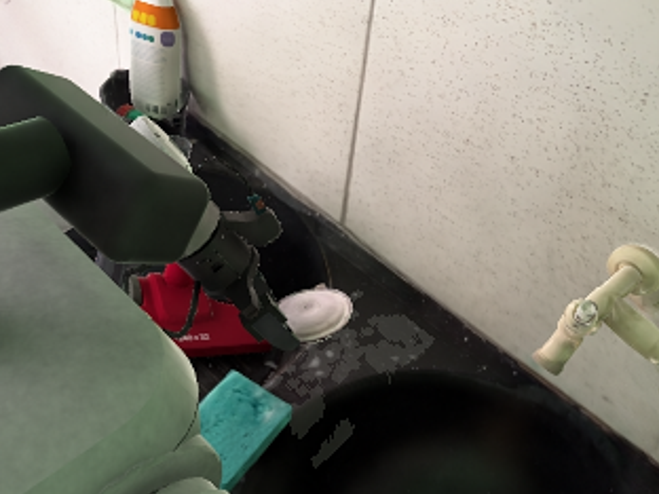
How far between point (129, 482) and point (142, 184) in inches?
5.16

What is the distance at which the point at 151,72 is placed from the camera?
48.90 inches

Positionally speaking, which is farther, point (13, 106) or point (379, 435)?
point (379, 435)

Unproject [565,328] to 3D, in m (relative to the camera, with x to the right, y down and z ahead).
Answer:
(0.209, 0.072, 0.719)

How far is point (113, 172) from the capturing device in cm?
33.3

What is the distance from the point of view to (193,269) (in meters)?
0.842

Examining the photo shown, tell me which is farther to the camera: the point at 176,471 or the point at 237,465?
the point at 237,465

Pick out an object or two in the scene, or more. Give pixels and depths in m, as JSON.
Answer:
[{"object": "cream wall tap", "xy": [603, 305], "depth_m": 0.758}, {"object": "round white disc", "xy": [317, 309], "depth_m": 0.940}, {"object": "white bottle", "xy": [159, 36], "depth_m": 1.207}]

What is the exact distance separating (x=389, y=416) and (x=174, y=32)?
25.50 inches

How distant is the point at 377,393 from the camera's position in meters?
1.035

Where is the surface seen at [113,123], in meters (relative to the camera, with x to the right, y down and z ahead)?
(-0.100, -0.057, 0.370)

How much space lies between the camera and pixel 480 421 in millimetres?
1056

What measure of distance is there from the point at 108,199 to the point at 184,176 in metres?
0.035

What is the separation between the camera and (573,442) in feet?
3.280

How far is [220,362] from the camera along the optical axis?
44.30 inches

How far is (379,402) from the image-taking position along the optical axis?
1.041m

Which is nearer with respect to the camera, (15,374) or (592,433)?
(15,374)

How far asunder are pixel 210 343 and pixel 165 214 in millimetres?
792
